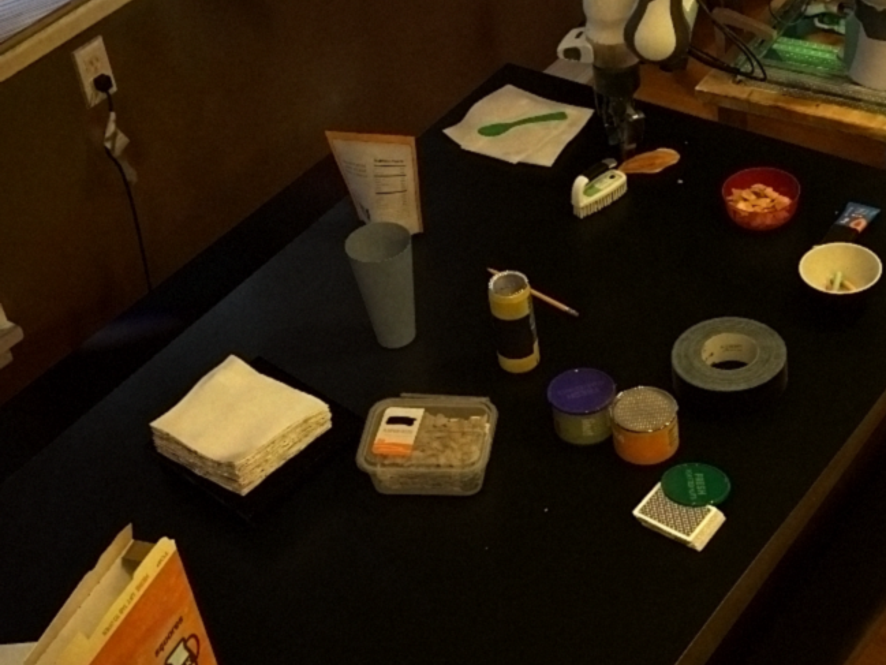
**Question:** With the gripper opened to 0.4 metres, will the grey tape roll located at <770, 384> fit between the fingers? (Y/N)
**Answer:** Y

